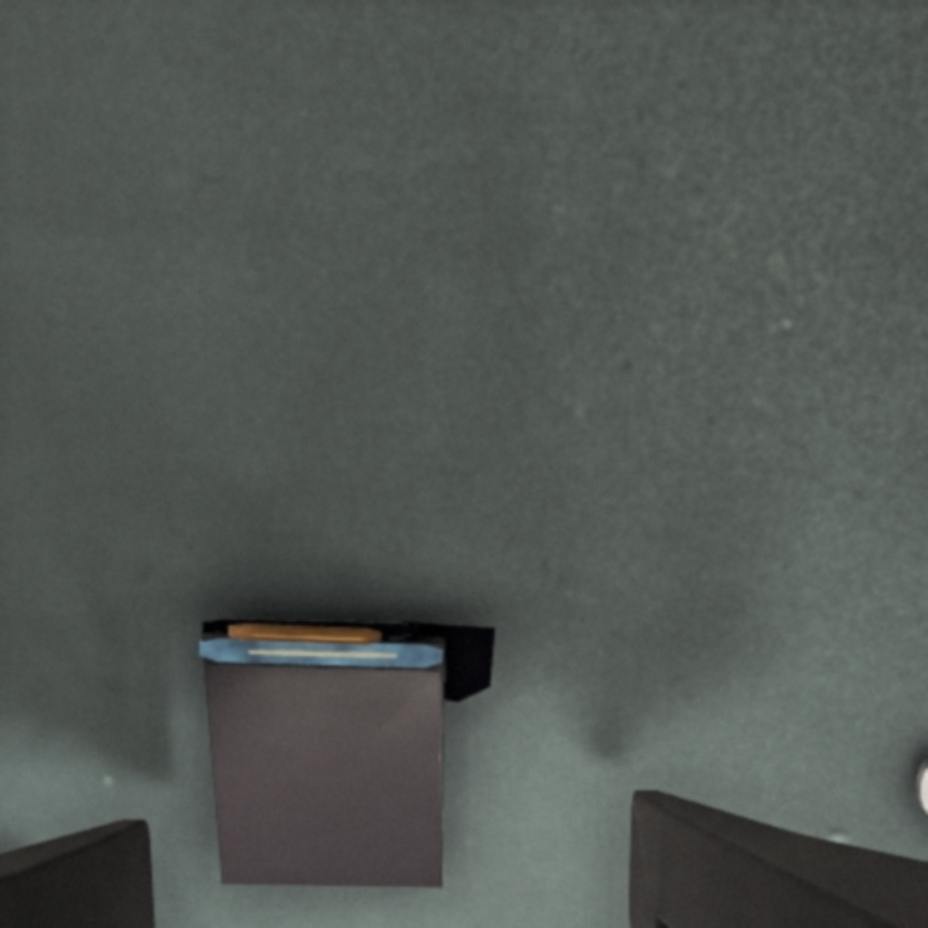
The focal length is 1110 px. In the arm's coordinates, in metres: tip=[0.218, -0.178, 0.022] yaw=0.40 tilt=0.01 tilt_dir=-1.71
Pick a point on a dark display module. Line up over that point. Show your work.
Dark display module: at (348, 774)
Where the gripper would land: (399, 803)
Gap right in the picture ≈ -0.006 m
Gap up in the picture ≈ 0.004 m
Picture right, in the arm's axes = (cos(yaw), sin(yaw)) = (cos(0.40), sin(0.40)) = (0.921, 0.389)
Picture up, in the arm's axes = (-sin(yaw), cos(yaw)) = (-0.389, 0.921)
Move = gap right * picture right + gap up * picture up = -0.006 * (0.921, 0.389) + 0.004 * (-0.389, 0.921) = (-0.007, 0.001) m
Target = tip + move = (0.218, -0.178) + (-0.007, 0.001) = (0.211, -0.177) m
Distance to move = sqrt((-0.007)^2 + 0.001^2) = 0.007 m
Lined up to begin with (within 0.02 m)? 0.007 < 0.02, so yes
